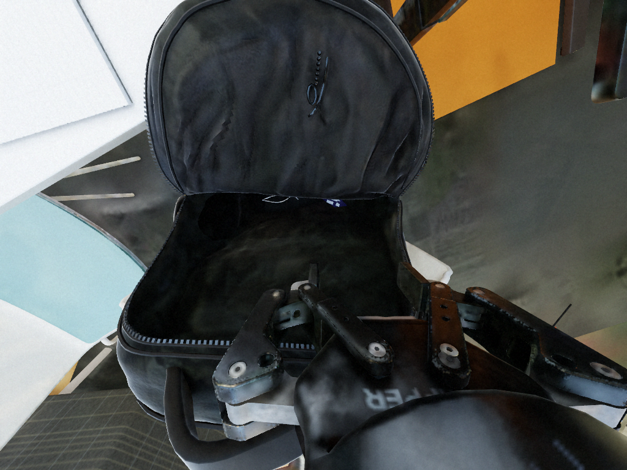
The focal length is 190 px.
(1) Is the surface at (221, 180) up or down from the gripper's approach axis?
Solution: Up.
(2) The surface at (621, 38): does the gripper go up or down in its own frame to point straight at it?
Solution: Up.
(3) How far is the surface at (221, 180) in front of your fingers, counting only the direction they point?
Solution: 3.1 in.
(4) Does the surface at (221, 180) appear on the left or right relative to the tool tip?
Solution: Left.
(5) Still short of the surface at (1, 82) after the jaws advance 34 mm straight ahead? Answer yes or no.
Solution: Yes.
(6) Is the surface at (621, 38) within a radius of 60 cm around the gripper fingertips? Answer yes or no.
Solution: Yes.
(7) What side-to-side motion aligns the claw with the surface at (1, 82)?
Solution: Left 13.5 in.
